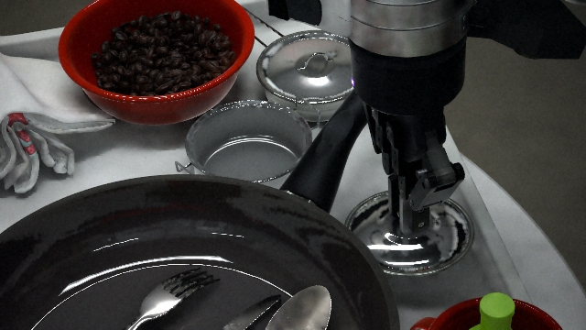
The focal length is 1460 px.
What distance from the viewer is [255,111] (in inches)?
46.37

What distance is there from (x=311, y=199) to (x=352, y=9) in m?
0.208

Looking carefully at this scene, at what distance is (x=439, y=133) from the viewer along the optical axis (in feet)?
3.134

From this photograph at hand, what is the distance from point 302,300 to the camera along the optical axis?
3.369 feet

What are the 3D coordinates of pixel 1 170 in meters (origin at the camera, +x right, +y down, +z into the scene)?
(-0.227, 0.005, 1.141)

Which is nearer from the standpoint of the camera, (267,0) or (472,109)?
(267,0)

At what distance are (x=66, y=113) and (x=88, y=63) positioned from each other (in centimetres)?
8.2

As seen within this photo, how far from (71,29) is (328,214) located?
0.318 meters

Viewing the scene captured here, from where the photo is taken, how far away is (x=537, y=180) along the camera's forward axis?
2237 millimetres

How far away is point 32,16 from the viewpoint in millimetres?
2611

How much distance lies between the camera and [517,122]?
7.684 feet

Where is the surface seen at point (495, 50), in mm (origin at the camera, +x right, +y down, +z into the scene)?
(344, -194, 2486)

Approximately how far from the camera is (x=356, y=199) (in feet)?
3.729

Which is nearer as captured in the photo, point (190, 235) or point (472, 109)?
point (190, 235)

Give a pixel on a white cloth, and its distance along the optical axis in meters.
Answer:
(49, 99), 1.205 meters

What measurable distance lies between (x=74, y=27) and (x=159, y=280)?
27.1 centimetres

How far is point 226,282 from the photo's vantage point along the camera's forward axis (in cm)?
106.8

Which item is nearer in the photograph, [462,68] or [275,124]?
[462,68]
